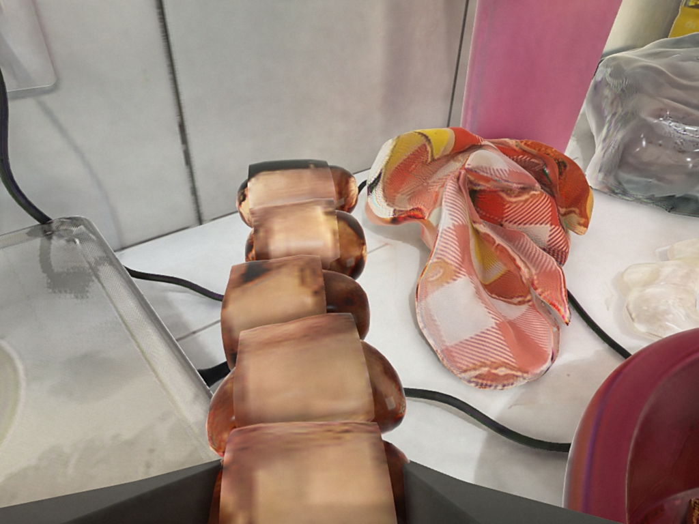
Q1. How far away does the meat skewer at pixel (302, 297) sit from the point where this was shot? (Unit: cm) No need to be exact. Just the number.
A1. 13

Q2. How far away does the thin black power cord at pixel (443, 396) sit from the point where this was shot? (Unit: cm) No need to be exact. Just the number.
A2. 27

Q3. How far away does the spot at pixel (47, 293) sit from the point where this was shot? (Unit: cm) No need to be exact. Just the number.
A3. 22

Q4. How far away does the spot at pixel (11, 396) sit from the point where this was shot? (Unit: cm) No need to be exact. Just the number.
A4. 17

